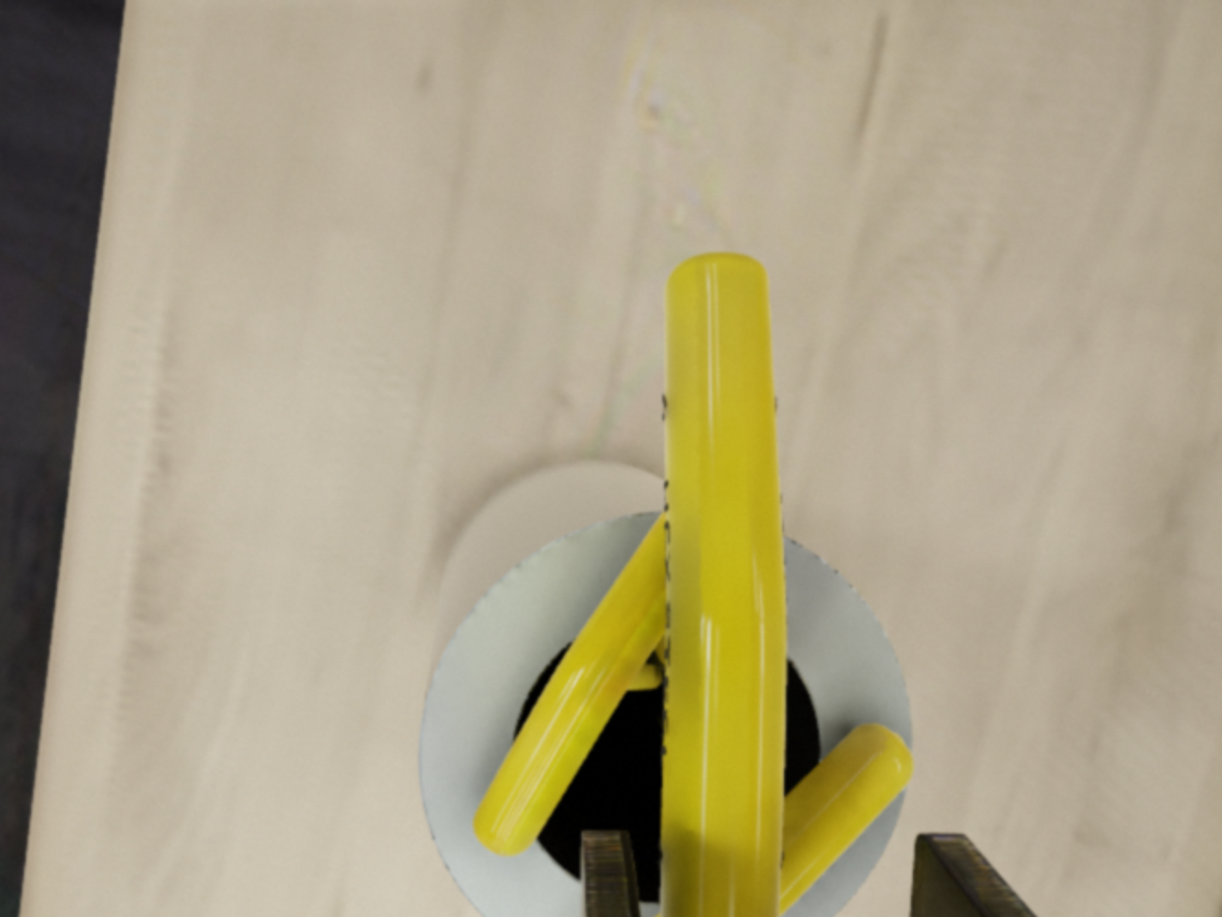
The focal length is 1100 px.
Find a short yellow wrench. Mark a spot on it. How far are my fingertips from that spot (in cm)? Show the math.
Where the fingertips would meet: pixel (763, 885), depth ≈ 16.5 cm
Short yellow wrench: pixel (829, 827), depth ≈ 20.3 cm
Ahead = object depth − fingertip depth = 20.3 − 16.5 = 3.8 cm
Right of the fingertips ≈ 2.0 cm
Down from the fingertips ≈ 0.0 cm
Straight-line distance = √(ahead² + right² + down²) = √(3.8² + 2.0² + 0.0²) = 4.3 cm
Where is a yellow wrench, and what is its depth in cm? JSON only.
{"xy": [547, 742], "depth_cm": 19.9}
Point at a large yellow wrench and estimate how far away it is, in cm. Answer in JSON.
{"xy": [746, 588], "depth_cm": 16.6}
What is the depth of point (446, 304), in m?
0.352
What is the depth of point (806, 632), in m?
0.215
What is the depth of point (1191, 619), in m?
0.383
